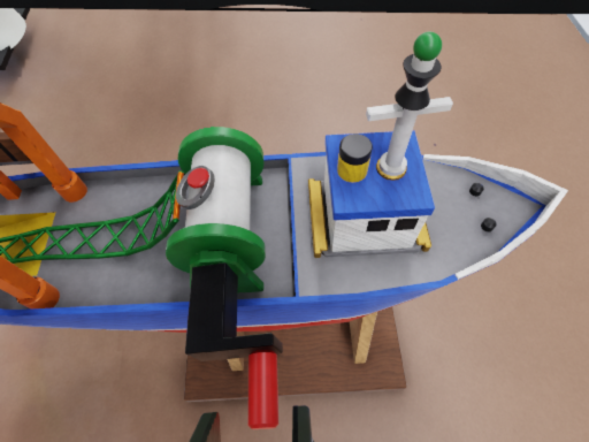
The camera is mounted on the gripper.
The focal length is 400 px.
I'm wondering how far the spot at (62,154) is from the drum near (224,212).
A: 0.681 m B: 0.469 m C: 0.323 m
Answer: B: 0.469 m
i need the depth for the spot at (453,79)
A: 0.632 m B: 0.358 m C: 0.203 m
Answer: A: 0.632 m
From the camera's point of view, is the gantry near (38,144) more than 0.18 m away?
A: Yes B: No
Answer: A: Yes
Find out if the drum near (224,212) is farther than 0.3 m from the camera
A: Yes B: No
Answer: B: No
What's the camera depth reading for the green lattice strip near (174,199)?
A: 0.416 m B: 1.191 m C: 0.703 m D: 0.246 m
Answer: D: 0.246 m
